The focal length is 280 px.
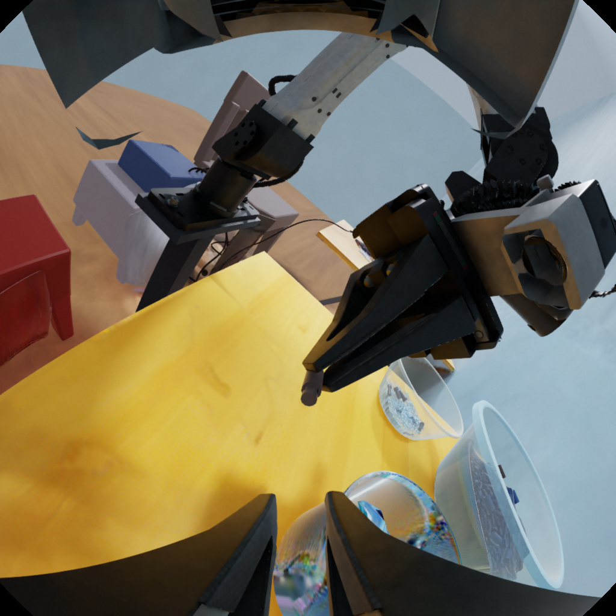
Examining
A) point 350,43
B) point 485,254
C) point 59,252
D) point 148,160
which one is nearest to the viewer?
point 485,254

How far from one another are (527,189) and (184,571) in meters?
0.173

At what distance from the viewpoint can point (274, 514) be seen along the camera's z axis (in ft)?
0.215

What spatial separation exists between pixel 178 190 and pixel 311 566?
0.375 metres

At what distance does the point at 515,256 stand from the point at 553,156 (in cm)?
14.4

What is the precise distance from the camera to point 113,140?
0.012 metres

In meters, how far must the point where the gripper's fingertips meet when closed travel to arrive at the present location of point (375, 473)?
0.090

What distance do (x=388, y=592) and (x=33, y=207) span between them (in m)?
0.735

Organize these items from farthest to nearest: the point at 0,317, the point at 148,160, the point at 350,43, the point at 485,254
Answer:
1. the point at 148,160
2. the point at 0,317
3. the point at 350,43
4. the point at 485,254

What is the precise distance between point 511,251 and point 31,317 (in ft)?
2.157

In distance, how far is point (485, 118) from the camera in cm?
15.7

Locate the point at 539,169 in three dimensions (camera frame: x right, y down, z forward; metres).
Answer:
(0.164, -0.098, 0.137)

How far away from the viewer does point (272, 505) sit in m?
0.063

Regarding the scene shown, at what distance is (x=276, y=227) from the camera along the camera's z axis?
3.564ft

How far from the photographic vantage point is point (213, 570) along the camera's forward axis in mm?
26

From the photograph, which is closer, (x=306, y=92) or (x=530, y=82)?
(x=530, y=82)

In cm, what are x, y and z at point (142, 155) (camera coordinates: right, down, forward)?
(-47.6, -43.8, 63.9)

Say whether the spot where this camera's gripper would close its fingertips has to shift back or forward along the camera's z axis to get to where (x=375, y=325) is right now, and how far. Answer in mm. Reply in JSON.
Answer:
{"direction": "forward", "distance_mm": 48}

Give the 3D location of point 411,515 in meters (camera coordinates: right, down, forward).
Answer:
(0.076, 0.153, 0.161)

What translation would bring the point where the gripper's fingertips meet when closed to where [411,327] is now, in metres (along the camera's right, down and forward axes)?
(0.049, -0.053, 0.051)

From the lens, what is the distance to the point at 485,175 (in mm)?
166

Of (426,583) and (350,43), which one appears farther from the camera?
(350,43)

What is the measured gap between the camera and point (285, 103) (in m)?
0.254

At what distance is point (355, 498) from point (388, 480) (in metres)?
0.030

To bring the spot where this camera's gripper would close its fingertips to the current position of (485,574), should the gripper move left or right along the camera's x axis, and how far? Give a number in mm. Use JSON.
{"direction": "right", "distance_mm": 25}

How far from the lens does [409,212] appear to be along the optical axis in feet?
0.414
